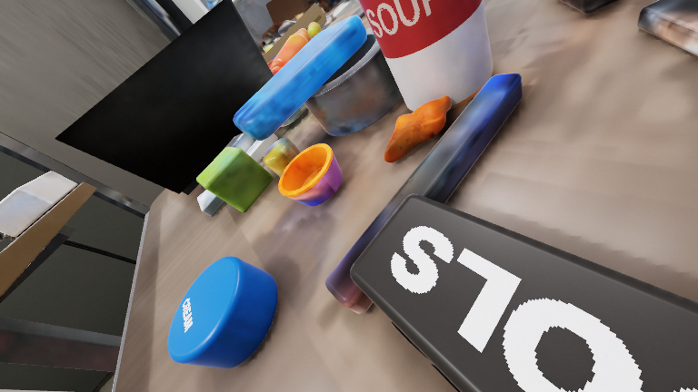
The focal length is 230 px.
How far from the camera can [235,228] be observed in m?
0.247

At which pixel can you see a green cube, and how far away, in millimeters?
(241, 181), 242 millimeters

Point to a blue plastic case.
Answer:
[302, 81]

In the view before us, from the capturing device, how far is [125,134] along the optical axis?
0.298 meters

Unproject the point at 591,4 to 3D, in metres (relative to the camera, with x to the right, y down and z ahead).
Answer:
(0.154, -0.122, 0.148)

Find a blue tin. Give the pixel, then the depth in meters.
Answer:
[243,309], 0.128 meters

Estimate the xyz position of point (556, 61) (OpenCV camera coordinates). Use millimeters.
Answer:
(130, -84, 145)

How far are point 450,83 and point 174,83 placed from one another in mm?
347

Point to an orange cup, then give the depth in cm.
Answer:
[312,158], 20.9 cm

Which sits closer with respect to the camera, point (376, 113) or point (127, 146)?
point (376, 113)

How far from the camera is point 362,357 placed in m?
0.105

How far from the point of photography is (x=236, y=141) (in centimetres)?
32.4

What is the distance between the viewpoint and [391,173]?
6.53 inches

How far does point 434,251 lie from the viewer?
7.3cm

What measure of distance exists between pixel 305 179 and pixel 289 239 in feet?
0.192

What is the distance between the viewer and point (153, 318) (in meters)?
0.229

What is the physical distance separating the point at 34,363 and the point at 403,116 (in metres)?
0.901

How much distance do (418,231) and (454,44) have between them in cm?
12.7

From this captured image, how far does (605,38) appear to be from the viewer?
0.443 feet

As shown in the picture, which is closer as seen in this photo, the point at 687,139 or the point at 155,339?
the point at 687,139

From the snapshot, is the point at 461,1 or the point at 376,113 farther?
the point at 376,113
